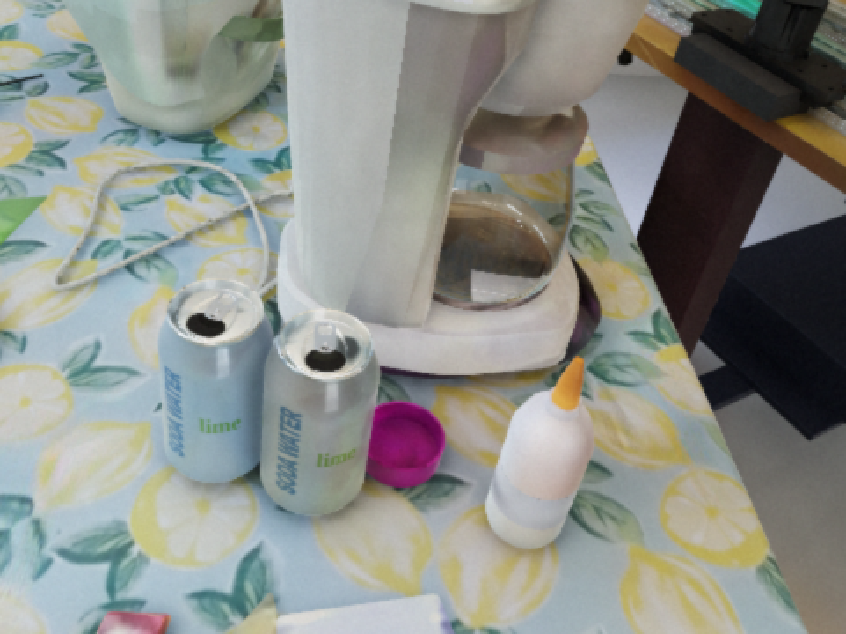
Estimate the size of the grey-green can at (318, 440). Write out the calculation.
Actual size ≈ 12.6 cm
Endpoints: (316, 515), (324, 310)
Apparent size = sqrt((324 - 316)^2 + (515 - 310)^2) = 205 px
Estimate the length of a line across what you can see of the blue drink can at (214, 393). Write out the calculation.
Actual size ≈ 12.7 cm
Endpoints: (214, 278), (214, 482)
Apparent size = 482 - 278 = 204 px
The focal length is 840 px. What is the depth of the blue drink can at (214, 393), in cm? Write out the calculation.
Depth = focal length * actual size / apparent size = 840 * 12.7 / 204 = 52.3 cm
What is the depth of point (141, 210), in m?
0.733
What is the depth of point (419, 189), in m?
0.506
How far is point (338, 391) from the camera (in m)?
0.452
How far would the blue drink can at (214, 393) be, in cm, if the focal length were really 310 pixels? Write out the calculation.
Depth = focal length * actual size / apparent size = 310 * 12.7 / 204 = 19.3 cm
